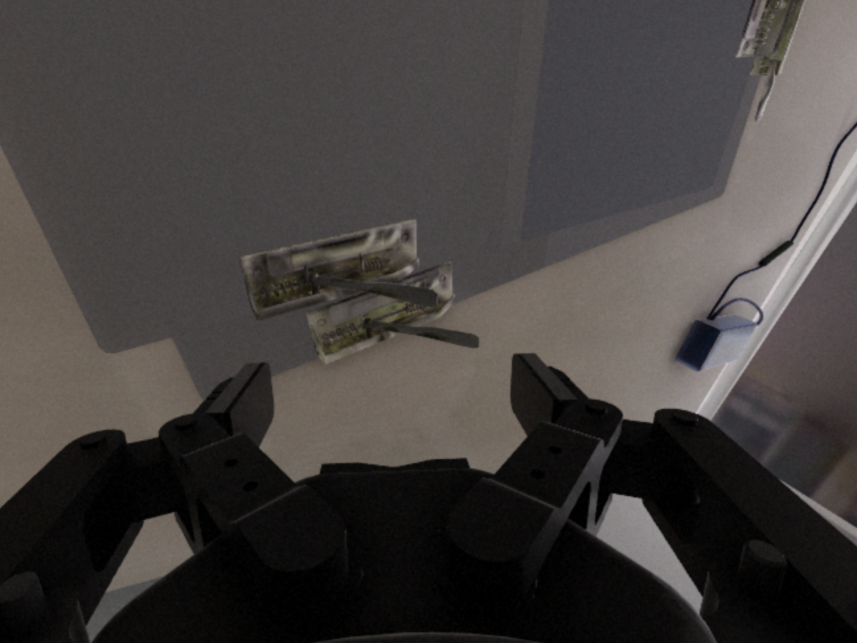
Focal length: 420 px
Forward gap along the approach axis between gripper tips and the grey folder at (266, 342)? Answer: 3.1 inches.
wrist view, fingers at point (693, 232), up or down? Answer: Up.
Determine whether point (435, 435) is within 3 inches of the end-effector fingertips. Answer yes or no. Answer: No.
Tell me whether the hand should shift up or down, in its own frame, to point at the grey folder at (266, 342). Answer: Down.
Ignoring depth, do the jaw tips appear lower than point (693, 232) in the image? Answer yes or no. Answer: Yes.
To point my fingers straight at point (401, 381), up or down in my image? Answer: Down.
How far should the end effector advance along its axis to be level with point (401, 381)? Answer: 5.3 inches.
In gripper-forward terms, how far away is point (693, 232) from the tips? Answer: 10.6 inches.
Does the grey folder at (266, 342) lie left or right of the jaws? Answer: Left.
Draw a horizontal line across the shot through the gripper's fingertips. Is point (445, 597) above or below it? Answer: Below.
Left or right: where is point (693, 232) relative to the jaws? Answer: Right.
